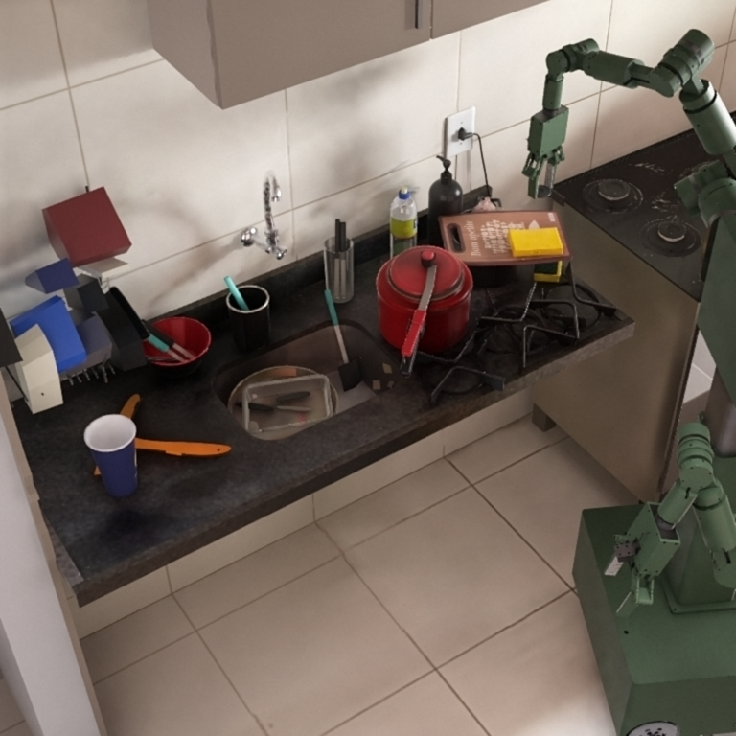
Q1. From the camera, how far is the brown cutting board at pixel (491, 228)? Give it in feet.
A1. 9.7

Q2. Ranking the wall socket at pixel (464, 121) and the spot at pixel (14, 68) by distance from the camera, which comes out farther?
A2. wall socket at pixel (464, 121)

Q3. Relative to the camera, is the tall blue cup at pixel (114, 433) nearer than the yellow sponge at pixel (521, 239)? (yes/no)
A3. yes

Q4. Need the farther of the spot at pixel (329, 520) and the clear tub at pixel (253, 427) from the camera.
A4. spot at pixel (329, 520)

Q5. Does the camera see the spot at pixel (509, 661) from a shorter distance than the spot at pixel (12, 275)? (yes/no)
A5. no

Q6. 5.3 feet: is the spot at pixel (166, 442) farther than that from the camera? (yes/no)
A6. yes

Q7. What distance separates the spot at pixel (14, 721) from the camera? Give it in feet.
A7. 10.3

Q8. Estimate the camera's range to the spot at pixel (403, 379). Give it in feet.
A8. 9.0

